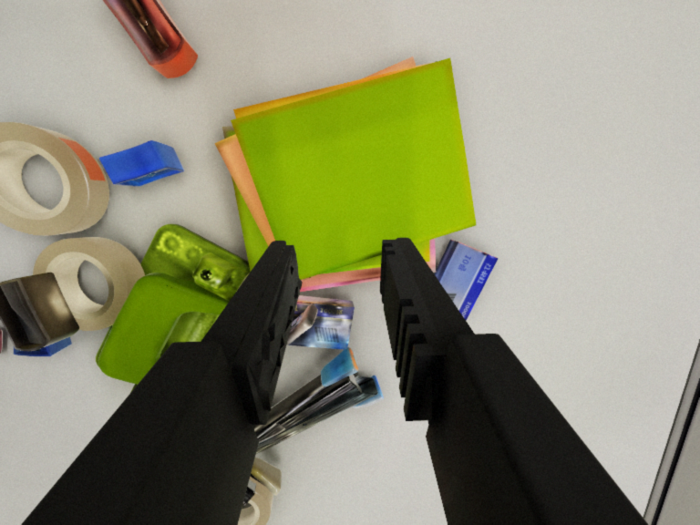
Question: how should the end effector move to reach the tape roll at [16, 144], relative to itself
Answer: 144 millimetres left, 24 millimetres up and 67 millimetres forward

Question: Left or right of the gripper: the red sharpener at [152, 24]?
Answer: left

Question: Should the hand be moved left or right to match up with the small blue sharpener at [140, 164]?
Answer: left

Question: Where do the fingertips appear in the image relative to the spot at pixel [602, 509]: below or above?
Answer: above

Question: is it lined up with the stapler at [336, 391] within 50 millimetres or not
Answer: no

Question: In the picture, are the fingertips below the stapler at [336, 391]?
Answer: no

